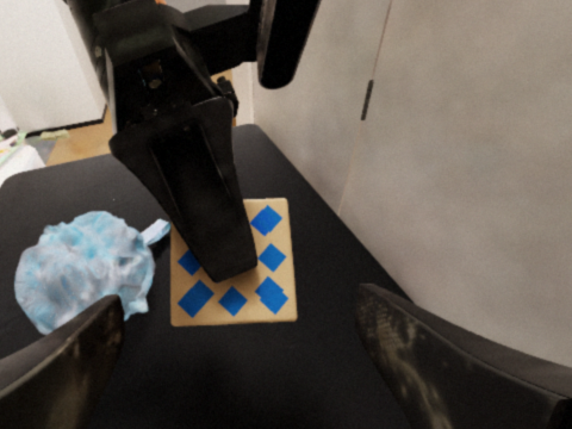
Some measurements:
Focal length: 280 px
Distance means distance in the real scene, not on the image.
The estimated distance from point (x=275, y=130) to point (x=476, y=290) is 45.5 centimetres.
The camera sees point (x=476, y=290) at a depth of 28.5 centimetres.
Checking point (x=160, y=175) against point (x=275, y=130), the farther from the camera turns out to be point (x=275, y=130).
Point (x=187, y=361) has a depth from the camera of 27.1 centimetres.
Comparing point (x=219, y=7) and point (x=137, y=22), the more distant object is point (x=219, y=7).
